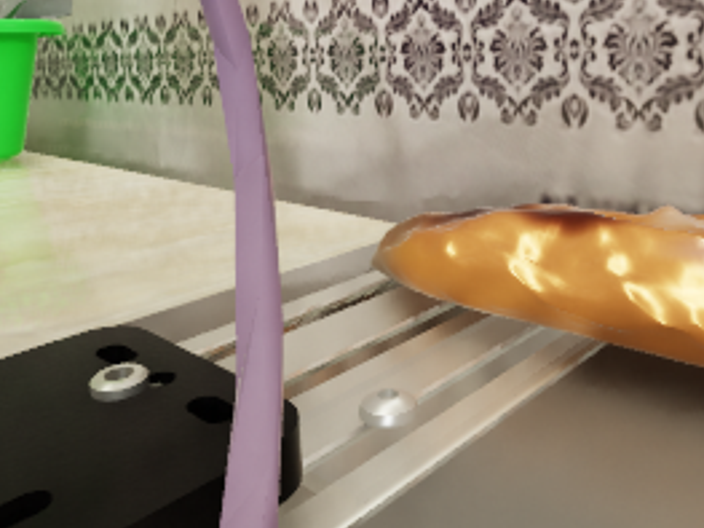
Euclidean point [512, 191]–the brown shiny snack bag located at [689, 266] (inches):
7.7
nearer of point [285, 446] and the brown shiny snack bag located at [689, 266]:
point [285, 446]
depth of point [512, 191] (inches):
13.3
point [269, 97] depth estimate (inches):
18.0
